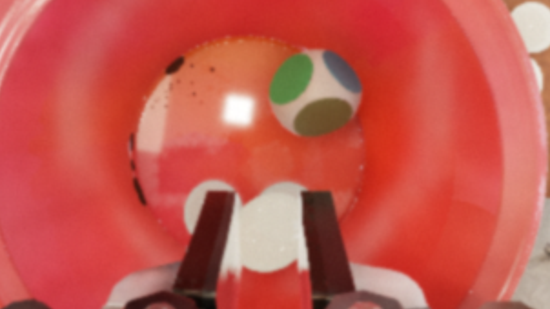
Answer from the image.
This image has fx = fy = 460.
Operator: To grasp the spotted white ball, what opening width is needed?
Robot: 2.5 cm
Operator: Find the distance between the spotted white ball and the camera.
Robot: 11.8 cm
